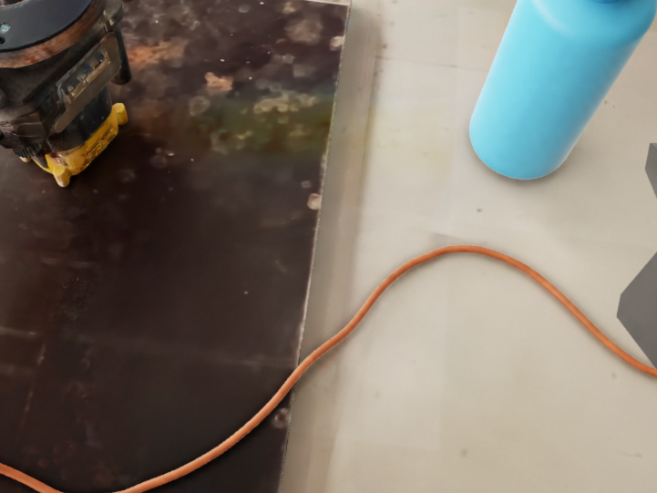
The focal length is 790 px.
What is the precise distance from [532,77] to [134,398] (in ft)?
1.519

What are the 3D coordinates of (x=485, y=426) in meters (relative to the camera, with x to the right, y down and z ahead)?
(0.149, 0.172, 0.746)

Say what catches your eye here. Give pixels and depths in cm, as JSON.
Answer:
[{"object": "blue water flask", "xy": [548, 77], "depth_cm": 70.3}, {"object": "cord", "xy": [604, 339], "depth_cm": 78.3}]

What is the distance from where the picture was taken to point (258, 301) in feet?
2.495

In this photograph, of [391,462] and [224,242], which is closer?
[391,462]

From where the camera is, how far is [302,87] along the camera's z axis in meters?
0.868

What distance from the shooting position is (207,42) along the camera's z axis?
88.6 centimetres

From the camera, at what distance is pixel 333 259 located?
0.811 metres

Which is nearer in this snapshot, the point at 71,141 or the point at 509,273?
the point at 71,141

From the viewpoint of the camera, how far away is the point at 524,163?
32.41 inches

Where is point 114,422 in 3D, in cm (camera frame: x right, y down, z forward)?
(-19.4, 15.9, 70.3)

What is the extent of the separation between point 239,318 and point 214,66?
0.968ft

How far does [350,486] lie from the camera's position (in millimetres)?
715

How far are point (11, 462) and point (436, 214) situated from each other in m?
0.480

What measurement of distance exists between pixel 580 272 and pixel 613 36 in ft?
0.856

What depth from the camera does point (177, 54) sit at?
877 millimetres

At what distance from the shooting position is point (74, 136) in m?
0.740

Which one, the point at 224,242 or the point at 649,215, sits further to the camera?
the point at 649,215
